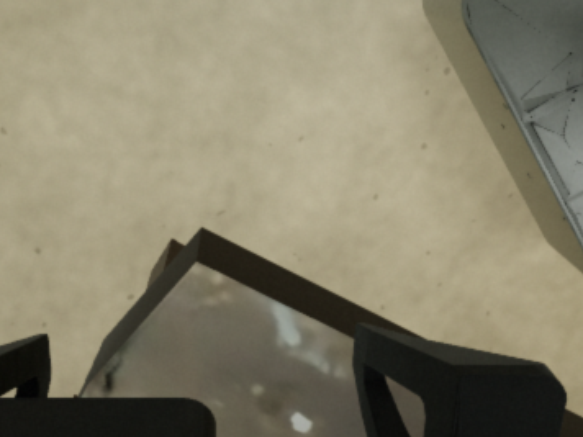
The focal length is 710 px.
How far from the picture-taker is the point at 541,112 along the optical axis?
897 mm

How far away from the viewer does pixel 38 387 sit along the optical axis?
0.613 ft

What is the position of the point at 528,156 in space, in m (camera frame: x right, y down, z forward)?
(0.299, -0.079, 0.945)

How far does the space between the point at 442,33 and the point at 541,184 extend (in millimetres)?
240

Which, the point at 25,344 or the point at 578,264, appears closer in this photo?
the point at 25,344

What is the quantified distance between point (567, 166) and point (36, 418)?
0.897 metres

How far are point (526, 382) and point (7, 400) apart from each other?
0.093 meters

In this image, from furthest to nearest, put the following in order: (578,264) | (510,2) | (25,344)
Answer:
(578,264)
(510,2)
(25,344)

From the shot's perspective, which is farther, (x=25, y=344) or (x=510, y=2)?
(x=510, y=2)

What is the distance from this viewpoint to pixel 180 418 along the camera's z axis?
0.388 ft

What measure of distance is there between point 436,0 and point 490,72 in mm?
141

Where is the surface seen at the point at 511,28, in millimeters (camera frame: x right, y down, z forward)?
(254, -222, 864)

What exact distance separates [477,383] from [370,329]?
59 mm

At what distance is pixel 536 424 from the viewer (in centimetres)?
13.6

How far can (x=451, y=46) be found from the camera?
99.3 centimetres

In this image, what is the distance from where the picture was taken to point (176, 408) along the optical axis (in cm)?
12.1

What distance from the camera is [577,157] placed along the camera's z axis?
0.920 metres

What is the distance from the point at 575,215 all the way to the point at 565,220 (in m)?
0.014

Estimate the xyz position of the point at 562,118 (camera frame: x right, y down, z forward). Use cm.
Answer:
(32.6, -12.1, 90.4)

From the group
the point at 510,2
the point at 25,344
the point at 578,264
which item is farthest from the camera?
the point at 578,264

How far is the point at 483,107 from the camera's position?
3.350 feet

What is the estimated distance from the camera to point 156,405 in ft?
0.401

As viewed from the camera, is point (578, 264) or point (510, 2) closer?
point (510, 2)
